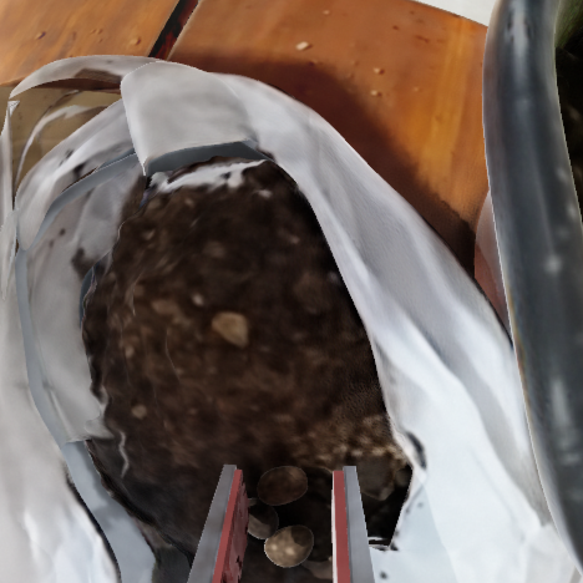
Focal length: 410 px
The forward distance from the fingertips along the gripper's axis to the spot at pixel (x=314, y=477) is 0.6 inches.
From the fingertips, the distance to the spot at pixel (x=429, y=416) comes to 1.9 inches.
In the plane perpendicular to the gripper's axis, the tool must move to align with the spot at pixel (x=398, y=419) by 1.3 inches right and 0.6 inches up.
The left/right displacement of the spot at pixel (x=314, y=477) relative to the tool tip is 0.3 inches right.
Moving straight along its axis, the tool tip reaches the level of the spot at pixel (x=398, y=419) after 0.7 inches.
